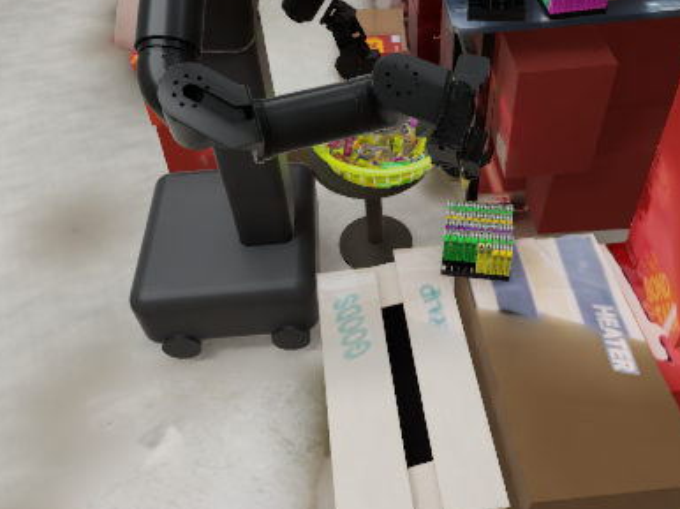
The brown carton located at column 432, row 434: less than 2 m from camera? yes
The spot at pixel column 191, row 344: less than 1.3 m from camera? no
The spot at pixel column 636, row 437: less than 1.9 m from camera? yes
The spot at pixel column 582, row 168: less than 3.7 m from camera? yes
The spot at pixel column 571, row 169: less than 1 m from camera? no
The spot at pixel column 233, row 203: less than 3.7 m from camera? yes
